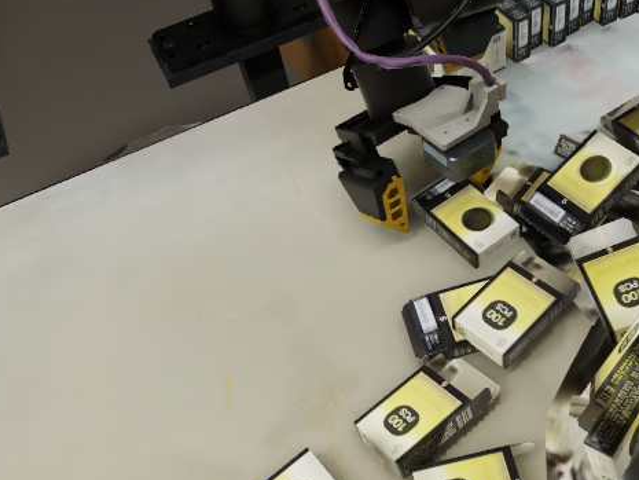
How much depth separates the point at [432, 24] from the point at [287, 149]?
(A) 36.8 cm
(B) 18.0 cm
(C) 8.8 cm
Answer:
(B) 18.0 cm
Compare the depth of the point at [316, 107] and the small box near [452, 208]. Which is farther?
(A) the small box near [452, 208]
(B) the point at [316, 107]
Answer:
(B) the point at [316, 107]
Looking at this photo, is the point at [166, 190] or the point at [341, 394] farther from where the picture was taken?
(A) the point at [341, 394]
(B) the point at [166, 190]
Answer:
(B) the point at [166, 190]
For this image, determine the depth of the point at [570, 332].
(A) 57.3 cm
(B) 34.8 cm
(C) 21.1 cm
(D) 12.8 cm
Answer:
(A) 57.3 cm
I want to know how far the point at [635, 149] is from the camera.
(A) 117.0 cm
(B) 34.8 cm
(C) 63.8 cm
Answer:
(C) 63.8 cm
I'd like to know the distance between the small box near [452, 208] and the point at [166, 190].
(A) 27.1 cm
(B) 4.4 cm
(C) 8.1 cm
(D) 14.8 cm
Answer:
(A) 27.1 cm
